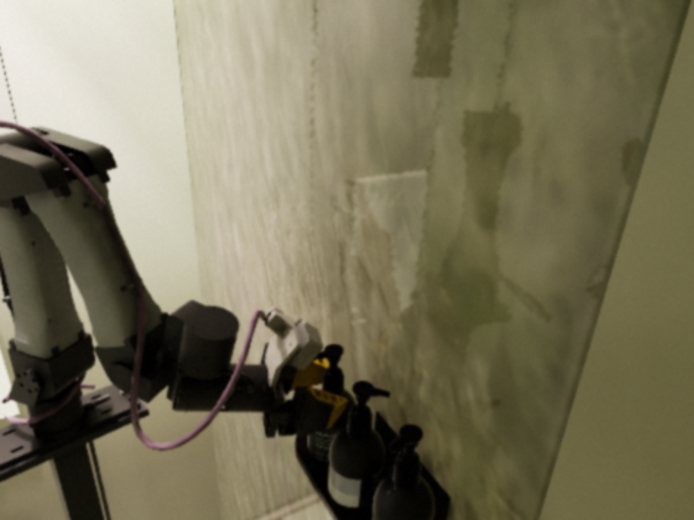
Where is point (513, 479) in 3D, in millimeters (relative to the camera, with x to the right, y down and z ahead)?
(153, 203, 476)

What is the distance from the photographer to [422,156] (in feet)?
1.687

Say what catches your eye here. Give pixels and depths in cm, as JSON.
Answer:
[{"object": "pump bottle", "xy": [350, 466], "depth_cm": 60.9}]

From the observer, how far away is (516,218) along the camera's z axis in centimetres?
41.9

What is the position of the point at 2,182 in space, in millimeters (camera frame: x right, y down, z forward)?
(-334, -75, 541)

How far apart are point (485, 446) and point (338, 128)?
39.9cm

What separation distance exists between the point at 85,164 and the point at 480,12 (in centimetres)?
42.1

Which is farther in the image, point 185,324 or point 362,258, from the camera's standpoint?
point 362,258

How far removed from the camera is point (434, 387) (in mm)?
566

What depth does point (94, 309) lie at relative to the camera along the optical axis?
1.955 ft

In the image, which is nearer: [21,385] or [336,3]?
[336,3]

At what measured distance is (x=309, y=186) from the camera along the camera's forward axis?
0.758m

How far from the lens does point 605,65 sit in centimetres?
32.9

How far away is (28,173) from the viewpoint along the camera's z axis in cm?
52.3

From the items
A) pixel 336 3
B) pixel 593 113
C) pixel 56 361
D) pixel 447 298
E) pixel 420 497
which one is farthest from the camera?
pixel 56 361

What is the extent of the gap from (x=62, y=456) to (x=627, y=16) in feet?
2.717

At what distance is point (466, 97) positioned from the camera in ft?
1.464

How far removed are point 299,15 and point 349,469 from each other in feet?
1.857
